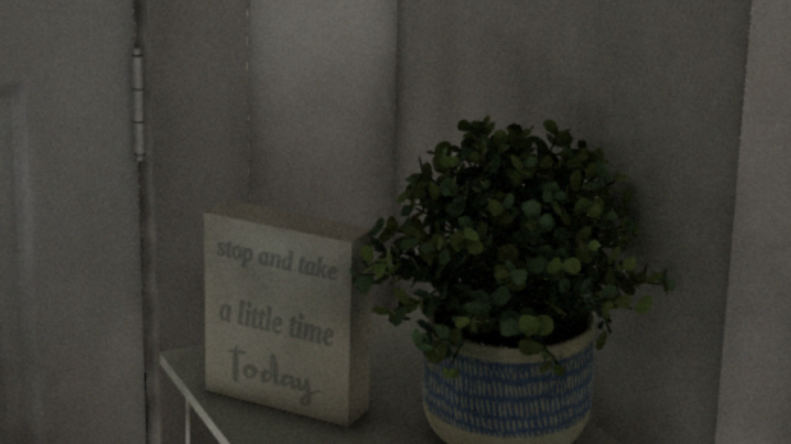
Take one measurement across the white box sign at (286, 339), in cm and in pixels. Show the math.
Physical size ≈ 17.8 cm
Endpoints: (285, 411), (288, 211)
Apparent size = √((288 − 285)² + (411 − 211)²) = 200 px
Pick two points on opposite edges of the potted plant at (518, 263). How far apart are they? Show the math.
Physical size ≈ 26.0 cm
Endpoints: (424, 410), (592, 150)
Apparent size = √((592 − 424)² + (410 − 150)²) = 310 px
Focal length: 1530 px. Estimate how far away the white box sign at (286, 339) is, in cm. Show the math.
Depth = focal length × physical size / apparent size = 1530 × 17.8 / 200 = 136.2 cm
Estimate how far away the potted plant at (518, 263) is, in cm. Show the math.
Depth = focal length × physical size / apparent size = 1530 × 26.0 / 310 = 128.3 cm
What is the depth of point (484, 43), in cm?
151.4
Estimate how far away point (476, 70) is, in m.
1.533
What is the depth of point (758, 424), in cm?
117.9
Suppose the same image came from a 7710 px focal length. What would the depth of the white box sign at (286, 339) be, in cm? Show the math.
Depth = focal length × physical size / apparent size = 7710 × 17.8 / 200 = 686.2 cm
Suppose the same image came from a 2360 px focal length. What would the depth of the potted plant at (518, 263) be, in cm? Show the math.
Depth = focal length × physical size / apparent size = 2360 × 26.0 / 310 = 197.9 cm
